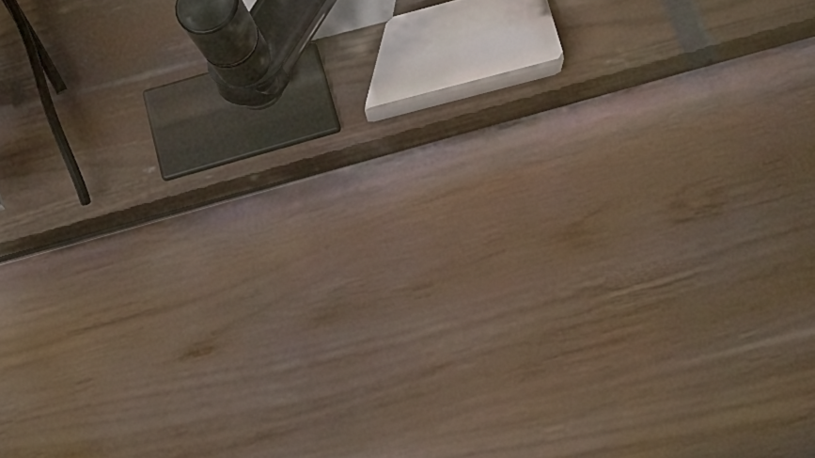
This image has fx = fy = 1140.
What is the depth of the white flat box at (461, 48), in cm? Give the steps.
Physical span ≈ 12.7 cm
Edges: (373, 72), (554, 24)
Span in the image = √((554 - 373)² + (72 - 24)²) = 187 px
Depth = focal length · physical span / span in the image = 1140 · 12.7 / 187 = 77.4 cm
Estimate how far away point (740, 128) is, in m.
0.71
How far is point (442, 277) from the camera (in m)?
0.70
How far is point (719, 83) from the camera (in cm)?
72.3
